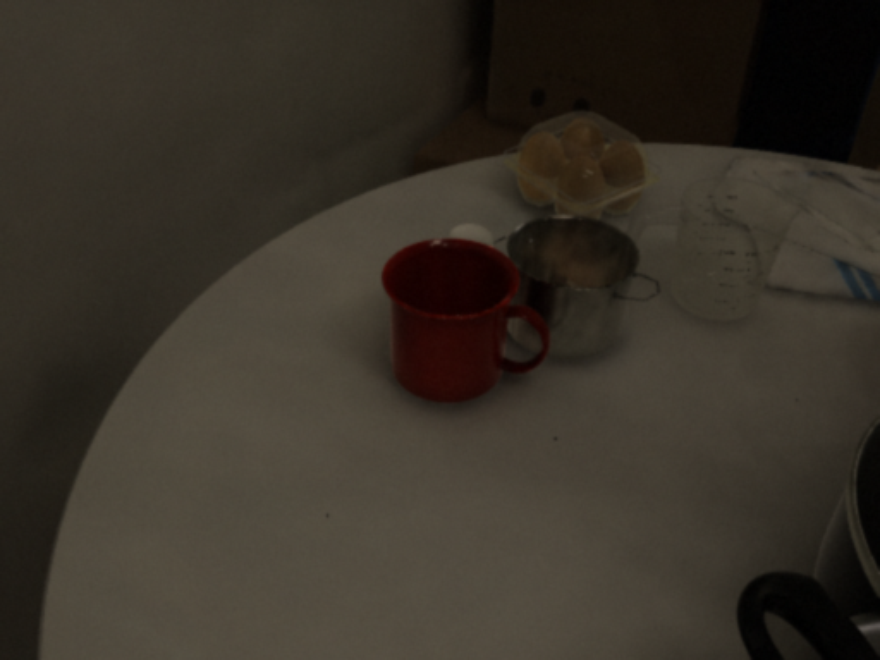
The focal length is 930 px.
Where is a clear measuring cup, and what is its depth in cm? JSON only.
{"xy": [736, 272], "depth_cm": 67.5}
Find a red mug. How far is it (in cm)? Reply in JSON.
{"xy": [447, 323], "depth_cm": 58.6}
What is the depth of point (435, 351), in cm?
60.2
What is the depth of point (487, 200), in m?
0.84
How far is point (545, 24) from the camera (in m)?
1.28
